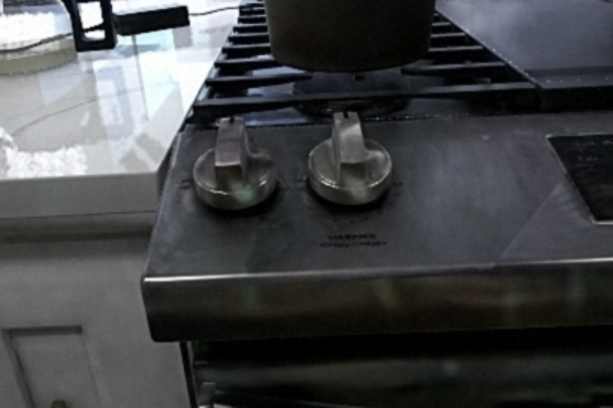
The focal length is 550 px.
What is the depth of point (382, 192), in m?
0.330
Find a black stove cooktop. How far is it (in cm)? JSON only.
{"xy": [516, 93], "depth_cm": 40.5}
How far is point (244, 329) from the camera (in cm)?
31.0
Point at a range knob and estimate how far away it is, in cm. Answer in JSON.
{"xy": [353, 169], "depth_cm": 30.9}
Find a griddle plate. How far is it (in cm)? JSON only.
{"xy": [527, 23], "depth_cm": 62.5}
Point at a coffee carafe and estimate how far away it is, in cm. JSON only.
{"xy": [45, 39], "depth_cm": 63.2}
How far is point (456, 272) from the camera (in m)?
0.295
